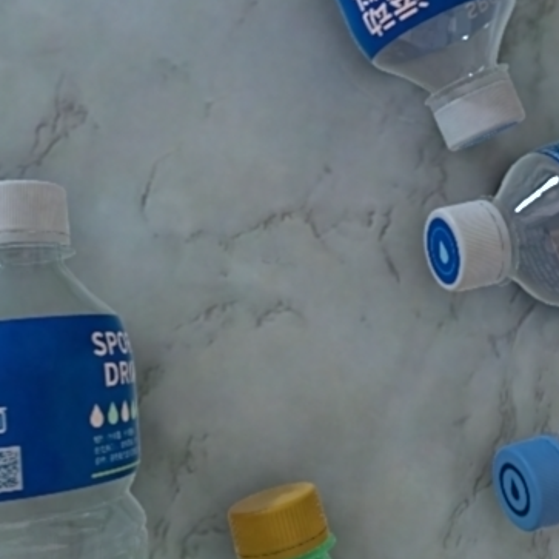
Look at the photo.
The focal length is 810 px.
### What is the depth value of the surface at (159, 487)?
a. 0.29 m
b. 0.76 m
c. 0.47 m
a.

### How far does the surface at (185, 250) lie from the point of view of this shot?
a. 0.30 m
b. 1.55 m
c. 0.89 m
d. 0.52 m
a.

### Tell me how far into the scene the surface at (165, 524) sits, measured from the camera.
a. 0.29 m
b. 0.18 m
a.

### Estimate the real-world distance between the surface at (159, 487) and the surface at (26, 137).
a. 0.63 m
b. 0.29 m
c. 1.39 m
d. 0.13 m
d.

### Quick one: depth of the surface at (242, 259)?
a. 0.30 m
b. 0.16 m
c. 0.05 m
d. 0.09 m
a.

